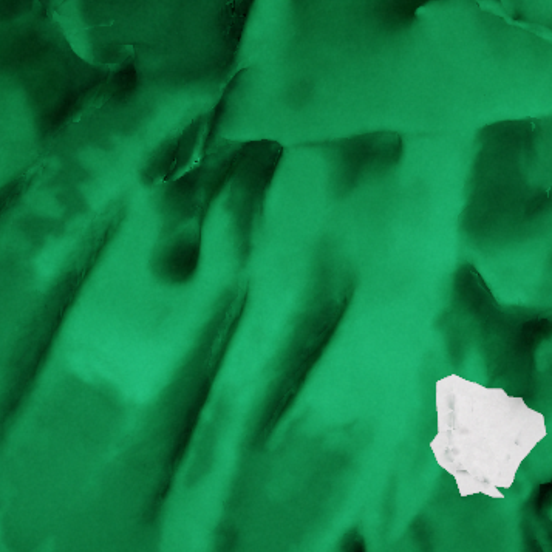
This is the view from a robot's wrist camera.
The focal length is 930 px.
sensor-to-pixel (138, 6) distance: 7.3 in.
sensor-to-pixel (370, 200) distance: 8.6 in.
sensor-to-pixel (327, 481) distance: 9.0 in.
sensor-to-pixel (257, 48) distance: 7.5 in.
sensor-to-pixel (393, 269) distance: 8.8 in.
sensor-to-pixel (47, 71) distance: 7.8 in.
